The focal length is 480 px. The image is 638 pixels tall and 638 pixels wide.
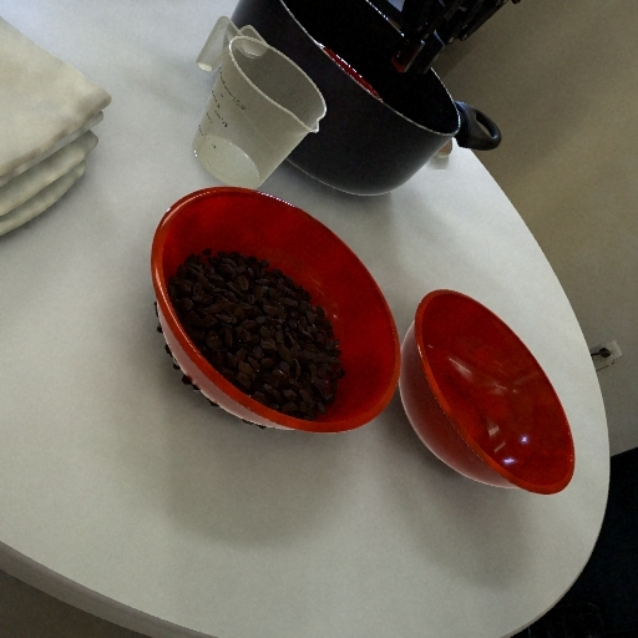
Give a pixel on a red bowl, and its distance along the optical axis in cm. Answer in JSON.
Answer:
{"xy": [359, 293], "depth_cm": 33.5}

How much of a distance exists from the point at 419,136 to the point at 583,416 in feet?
1.20

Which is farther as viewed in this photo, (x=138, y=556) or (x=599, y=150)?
(x=599, y=150)

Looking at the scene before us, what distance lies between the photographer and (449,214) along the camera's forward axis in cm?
63.8

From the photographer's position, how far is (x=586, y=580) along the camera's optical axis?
739mm

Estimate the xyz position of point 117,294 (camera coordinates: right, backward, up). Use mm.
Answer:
(-114, -273, 14)

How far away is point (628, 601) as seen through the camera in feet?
2.25

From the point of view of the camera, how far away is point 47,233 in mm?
268

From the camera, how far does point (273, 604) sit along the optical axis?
231 mm

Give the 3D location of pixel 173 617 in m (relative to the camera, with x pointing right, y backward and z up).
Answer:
(-0.061, -0.204, -0.126)

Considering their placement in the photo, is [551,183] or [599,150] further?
[551,183]

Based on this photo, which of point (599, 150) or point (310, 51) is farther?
point (599, 150)

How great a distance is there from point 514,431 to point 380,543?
173 mm

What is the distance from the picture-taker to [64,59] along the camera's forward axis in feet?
1.16

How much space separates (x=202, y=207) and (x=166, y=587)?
7.65 inches

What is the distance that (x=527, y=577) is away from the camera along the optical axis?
0.35 meters

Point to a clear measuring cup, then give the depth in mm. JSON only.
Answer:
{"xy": [241, 130], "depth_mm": 344}

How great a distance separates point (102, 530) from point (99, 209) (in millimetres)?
187

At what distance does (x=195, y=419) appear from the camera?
25.9 cm
